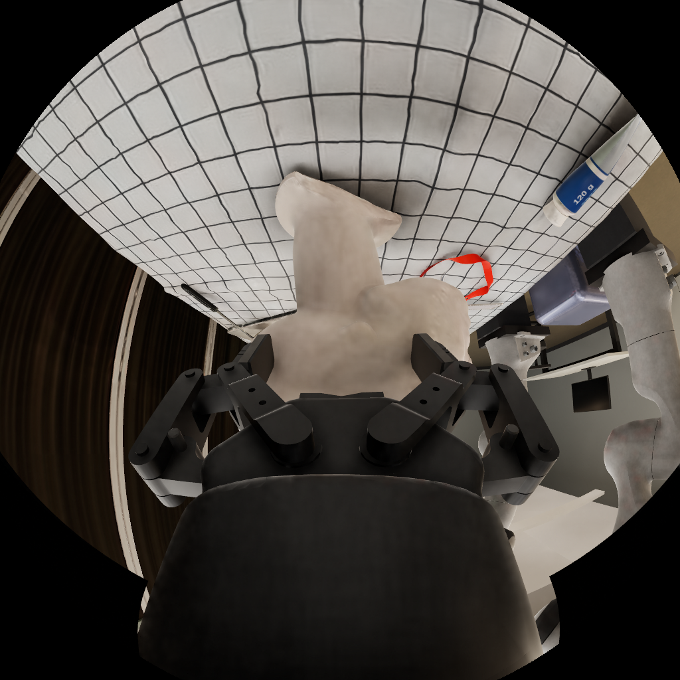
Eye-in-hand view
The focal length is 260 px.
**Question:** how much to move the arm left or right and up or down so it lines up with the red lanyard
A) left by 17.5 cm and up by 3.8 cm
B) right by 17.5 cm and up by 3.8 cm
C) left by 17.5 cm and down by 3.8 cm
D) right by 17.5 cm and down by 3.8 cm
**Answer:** B)

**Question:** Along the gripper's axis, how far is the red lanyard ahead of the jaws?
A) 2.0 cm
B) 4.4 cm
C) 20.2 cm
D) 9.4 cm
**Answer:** C)

